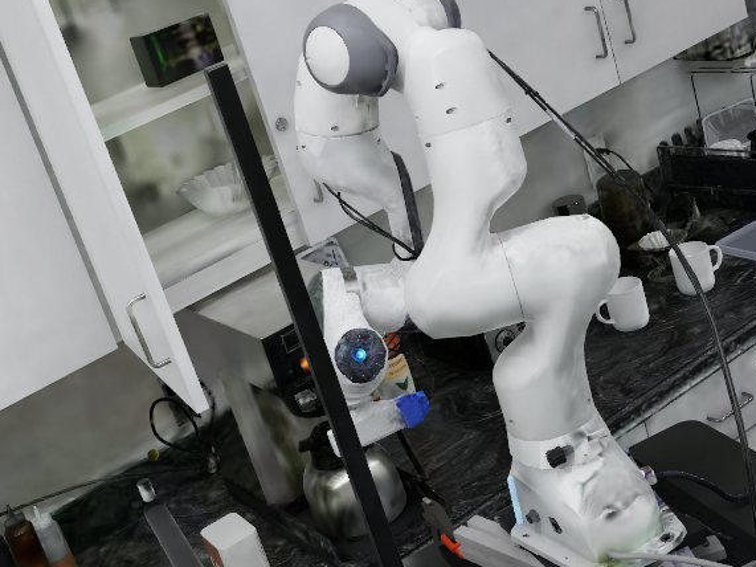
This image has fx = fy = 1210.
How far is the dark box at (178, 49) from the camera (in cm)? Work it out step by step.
True span: about 15.2 cm
Edge pixels: (139, 64), (216, 36)
Span in the image = sqrt((216 - 139)^2 + (64 - 36)^2) = 82 px
Depth = focal length * true span / span in the image = 1210 * 15.2 / 82 = 224.3 cm
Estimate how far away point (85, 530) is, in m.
2.382
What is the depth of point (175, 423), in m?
2.472
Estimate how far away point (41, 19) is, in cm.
151.2
